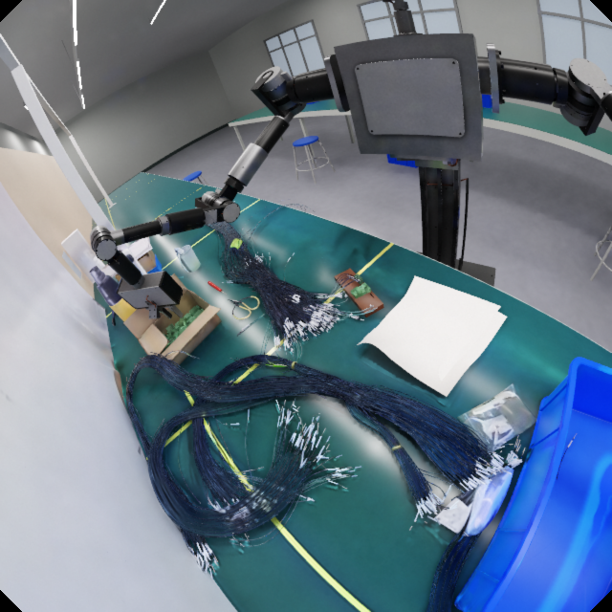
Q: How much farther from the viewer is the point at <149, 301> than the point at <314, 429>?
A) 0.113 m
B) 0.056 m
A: A
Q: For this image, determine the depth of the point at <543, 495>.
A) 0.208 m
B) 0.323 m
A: A
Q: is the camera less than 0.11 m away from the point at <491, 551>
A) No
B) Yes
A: A
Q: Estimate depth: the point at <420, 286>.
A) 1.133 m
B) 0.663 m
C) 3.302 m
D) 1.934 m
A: B
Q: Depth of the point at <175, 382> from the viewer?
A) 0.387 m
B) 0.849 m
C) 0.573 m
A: C
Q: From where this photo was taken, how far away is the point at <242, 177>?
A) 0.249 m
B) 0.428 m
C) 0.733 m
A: C
